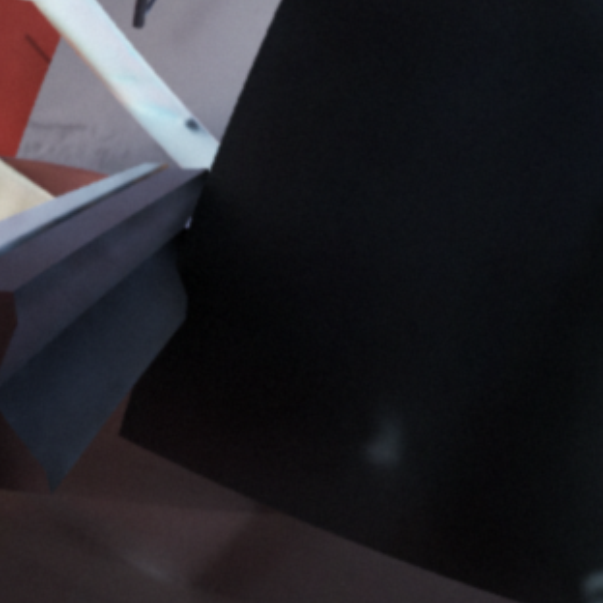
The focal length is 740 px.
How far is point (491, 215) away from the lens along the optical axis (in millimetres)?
108

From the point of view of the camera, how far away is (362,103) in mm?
117

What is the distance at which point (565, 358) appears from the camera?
0.332 ft

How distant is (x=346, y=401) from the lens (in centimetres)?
10.5

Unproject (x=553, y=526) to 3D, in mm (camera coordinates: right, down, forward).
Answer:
(34, 32, 96)

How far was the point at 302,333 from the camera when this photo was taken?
4.29 inches

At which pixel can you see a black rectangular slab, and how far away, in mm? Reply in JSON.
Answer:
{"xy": [457, 325], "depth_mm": 105}

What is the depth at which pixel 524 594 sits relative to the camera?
0.09m

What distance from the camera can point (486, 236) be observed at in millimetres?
108

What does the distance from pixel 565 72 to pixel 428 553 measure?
0.258ft

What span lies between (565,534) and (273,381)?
0.05 meters

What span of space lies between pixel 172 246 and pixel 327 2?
0.164ft

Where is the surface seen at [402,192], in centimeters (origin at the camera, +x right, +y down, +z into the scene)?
(1.5, -1.7, 11.2)

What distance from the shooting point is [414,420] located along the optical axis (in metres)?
0.10
